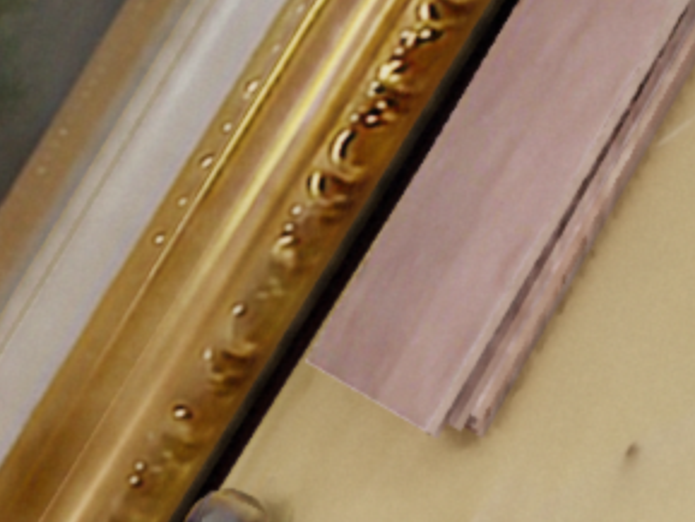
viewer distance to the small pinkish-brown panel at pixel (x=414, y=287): 75 cm
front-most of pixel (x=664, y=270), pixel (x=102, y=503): pixel (x=664, y=270)
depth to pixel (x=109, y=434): 86 cm
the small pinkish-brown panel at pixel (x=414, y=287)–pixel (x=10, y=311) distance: 20 cm
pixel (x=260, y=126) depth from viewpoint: 86 cm
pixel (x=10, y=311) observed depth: 86 cm
